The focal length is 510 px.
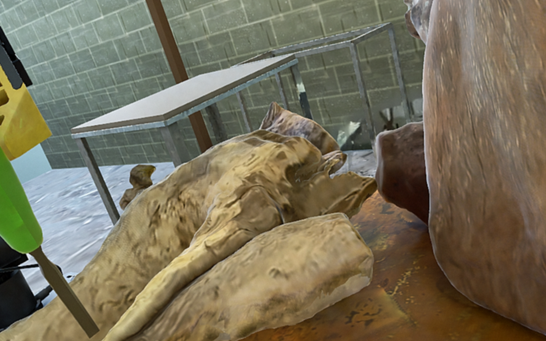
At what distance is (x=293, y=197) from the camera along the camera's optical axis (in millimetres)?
481

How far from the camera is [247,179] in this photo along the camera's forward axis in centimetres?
46.3

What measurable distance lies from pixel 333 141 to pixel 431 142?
162mm

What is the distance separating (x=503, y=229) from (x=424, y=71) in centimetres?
13.7

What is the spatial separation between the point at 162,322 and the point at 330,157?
24.6cm

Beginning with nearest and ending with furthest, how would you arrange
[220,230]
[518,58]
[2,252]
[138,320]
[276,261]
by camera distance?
[518,58]
[138,320]
[276,261]
[220,230]
[2,252]

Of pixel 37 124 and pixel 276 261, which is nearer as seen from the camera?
pixel 37 124

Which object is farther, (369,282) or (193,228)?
(193,228)

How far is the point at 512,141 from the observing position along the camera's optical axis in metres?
0.317

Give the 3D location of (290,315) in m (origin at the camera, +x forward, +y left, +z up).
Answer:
(0.393, -0.013, -0.111)

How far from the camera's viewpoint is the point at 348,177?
50.1 cm

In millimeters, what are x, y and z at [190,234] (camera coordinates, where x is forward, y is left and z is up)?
(508, 82, -63)

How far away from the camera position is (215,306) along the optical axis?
1.245 ft

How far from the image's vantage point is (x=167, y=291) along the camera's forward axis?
39.1 cm

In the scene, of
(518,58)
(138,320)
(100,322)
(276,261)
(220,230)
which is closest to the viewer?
(518,58)

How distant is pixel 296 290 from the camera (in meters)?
0.390

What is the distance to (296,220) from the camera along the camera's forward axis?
1.588 feet

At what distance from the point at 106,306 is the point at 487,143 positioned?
36.0cm

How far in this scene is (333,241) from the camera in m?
0.399

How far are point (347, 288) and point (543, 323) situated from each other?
13.9 centimetres

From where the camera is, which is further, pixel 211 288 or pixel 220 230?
pixel 220 230

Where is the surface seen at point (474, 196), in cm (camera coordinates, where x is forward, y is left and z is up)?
(37.7, -14.9, -1.9)

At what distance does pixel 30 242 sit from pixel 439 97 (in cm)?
30.1
